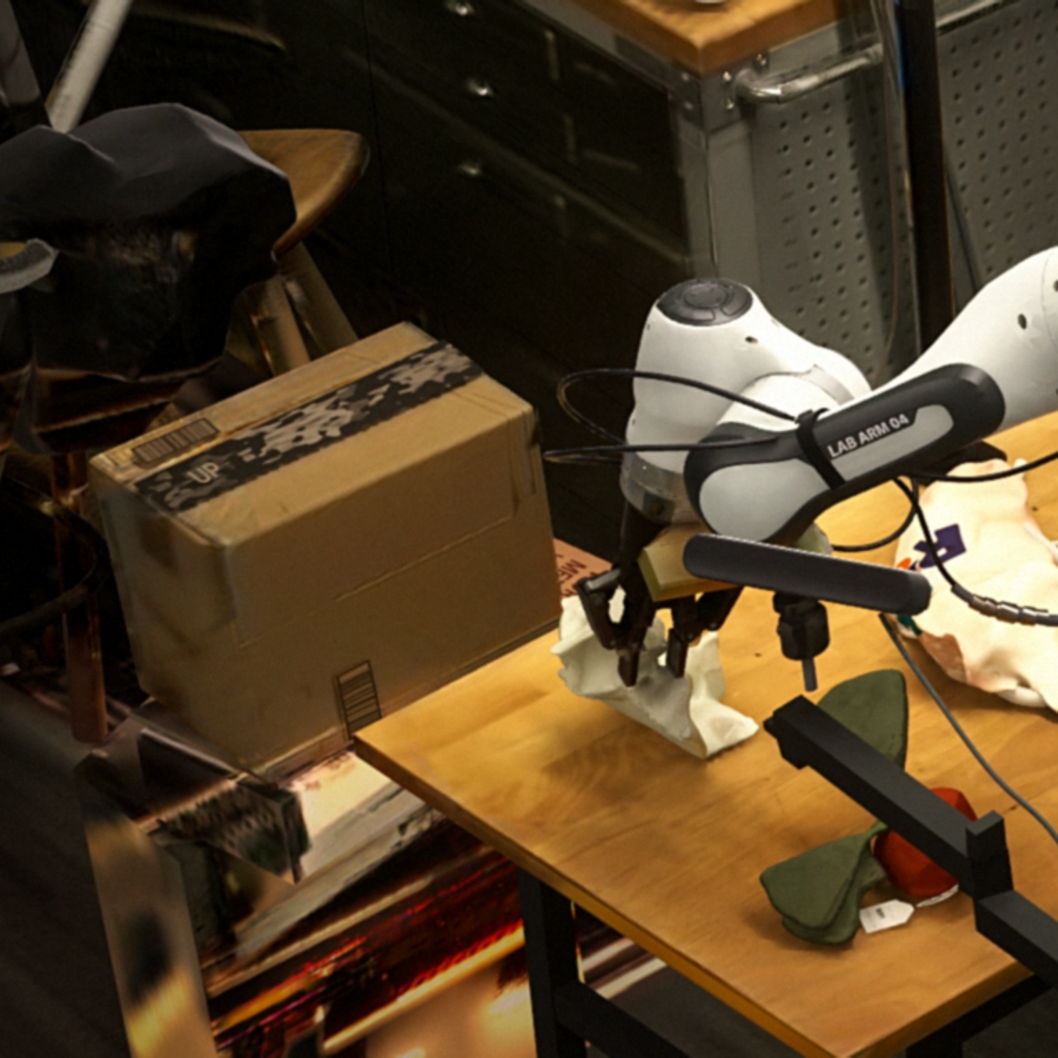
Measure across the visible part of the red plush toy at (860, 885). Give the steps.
True span ≈ 7.3 cm
Edge pixels: (841, 839), (879, 929)
Apparent span = sqrt((879 - 841)^2 + (929 - 839)^2) = 98 px
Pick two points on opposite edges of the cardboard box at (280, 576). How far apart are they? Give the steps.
True span ≈ 40.8 cm
Edge pixels: (129, 643), (541, 463)
Apparent span = sqrt((541 - 129)^2 + (643 - 463)^2) = 450 px
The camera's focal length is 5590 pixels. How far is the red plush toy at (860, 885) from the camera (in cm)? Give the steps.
Distance = focal length * true span / apparent span = 5590 * 7.3 / 98 = 416.4 cm
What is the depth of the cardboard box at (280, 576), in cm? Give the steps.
Distance = focal length * true span / apparent span = 5590 * 40.8 / 450 = 506.8 cm
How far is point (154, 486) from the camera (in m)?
4.89
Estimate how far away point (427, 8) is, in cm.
565.4
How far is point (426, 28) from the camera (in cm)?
567.2
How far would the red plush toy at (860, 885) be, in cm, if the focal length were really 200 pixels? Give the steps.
Distance = focal length * true span / apparent span = 200 * 7.3 / 98 = 14.9 cm
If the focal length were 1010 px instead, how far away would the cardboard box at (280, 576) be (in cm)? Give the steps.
Distance = focal length * true span / apparent span = 1010 * 40.8 / 450 = 91.6 cm
